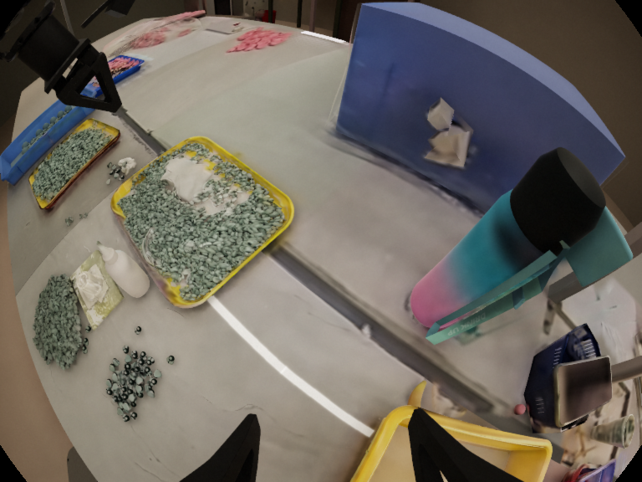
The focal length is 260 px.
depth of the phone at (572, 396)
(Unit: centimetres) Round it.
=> ~17 cm
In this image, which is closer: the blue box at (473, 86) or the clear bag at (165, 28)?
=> the blue box
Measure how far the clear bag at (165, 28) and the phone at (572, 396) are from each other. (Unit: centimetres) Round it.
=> ~179 cm
